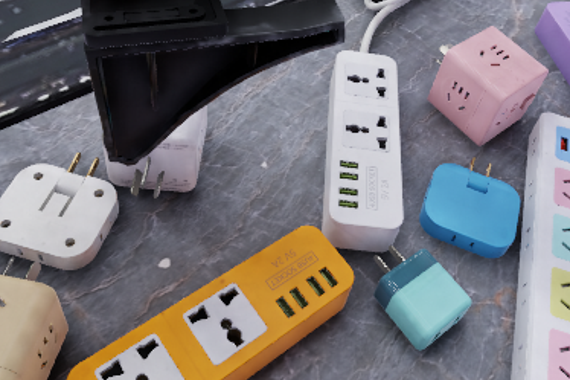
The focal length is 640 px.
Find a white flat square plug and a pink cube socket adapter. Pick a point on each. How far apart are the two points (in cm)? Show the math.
White flat square plug: pixel (76, 222), depth: about 38.6 cm
Pink cube socket adapter: pixel (476, 104), depth: about 48.3 cm
Gap across the image: about 27.1 cm
Depth gap = 48.3 - 38.6 = 9.7 cm
Straight-line distance = sqrt(gap across the image^2 + depth gap^2) = sqrt(27.1^2 + 9.7^2) = 28.8 cm
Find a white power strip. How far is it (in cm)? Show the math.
Position in the image: (361, 107)
Edge pixels: (326, 149), (400, 153)
Apparent size = sqrt((400 - 326)^2 + (153 - 149)^2) = 74 px
Actual size: about 5.2 cm
Distance from the camera = focal length * actual size / apparent size = 640 * 5.2 / 74 = 45.0 cm
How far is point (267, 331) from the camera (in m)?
0.35
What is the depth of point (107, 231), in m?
0.40
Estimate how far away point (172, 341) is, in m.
0.34
